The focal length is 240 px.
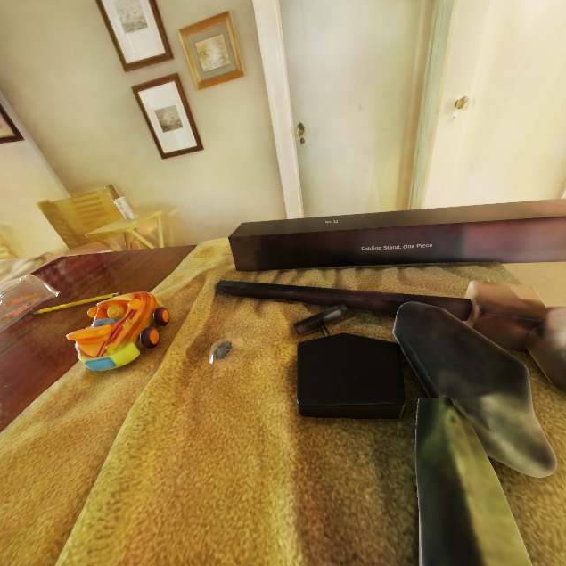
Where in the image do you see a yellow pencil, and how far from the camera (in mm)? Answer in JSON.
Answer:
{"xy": [55, 307], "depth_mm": 462}

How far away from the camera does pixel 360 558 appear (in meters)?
0.141

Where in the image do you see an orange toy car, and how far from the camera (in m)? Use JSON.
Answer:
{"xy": [117, 346], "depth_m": 0.291}

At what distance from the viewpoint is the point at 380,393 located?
0.650ft

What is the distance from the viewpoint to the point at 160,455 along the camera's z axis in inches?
8.09

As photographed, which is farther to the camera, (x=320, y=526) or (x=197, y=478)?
(x=197, y=478)

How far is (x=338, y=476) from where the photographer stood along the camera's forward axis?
175mm

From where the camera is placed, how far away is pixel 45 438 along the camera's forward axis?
0.237m

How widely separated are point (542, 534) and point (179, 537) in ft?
0.742

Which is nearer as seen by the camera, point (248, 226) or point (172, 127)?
point (248, 226)

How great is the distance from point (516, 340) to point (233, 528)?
0.291 metres

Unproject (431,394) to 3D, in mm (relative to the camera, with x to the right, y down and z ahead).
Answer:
(123, 92, 198)

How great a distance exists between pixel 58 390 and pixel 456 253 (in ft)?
1.859

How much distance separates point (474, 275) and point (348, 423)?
0.286 metres

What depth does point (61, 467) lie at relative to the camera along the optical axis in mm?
215

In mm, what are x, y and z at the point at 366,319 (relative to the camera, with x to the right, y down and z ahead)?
(105, 46, 301)

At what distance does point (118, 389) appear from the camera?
10.85 inches

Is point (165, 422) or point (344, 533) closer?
point (344, 533)

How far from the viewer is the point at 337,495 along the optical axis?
0.543 ft

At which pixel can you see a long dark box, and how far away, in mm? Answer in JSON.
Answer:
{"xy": [502, 223], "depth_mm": 335}
